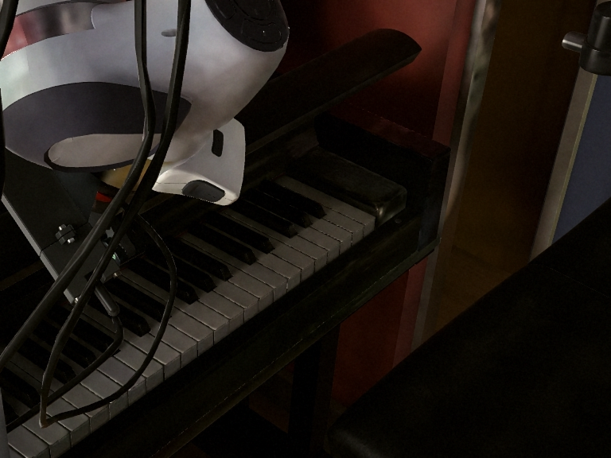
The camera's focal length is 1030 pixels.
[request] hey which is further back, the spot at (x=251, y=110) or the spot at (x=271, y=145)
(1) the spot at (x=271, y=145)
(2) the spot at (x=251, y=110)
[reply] 1
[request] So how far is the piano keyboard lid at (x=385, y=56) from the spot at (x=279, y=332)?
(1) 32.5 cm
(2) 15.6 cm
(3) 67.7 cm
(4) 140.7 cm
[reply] 1
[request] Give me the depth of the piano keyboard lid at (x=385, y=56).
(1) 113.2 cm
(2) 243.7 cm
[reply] 1
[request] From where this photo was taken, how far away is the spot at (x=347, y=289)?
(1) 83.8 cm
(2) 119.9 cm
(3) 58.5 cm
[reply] 2
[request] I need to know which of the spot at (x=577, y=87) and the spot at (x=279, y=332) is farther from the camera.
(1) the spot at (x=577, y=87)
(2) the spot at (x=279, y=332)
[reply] 1
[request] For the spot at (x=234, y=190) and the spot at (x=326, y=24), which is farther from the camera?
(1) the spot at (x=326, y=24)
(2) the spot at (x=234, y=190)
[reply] 1
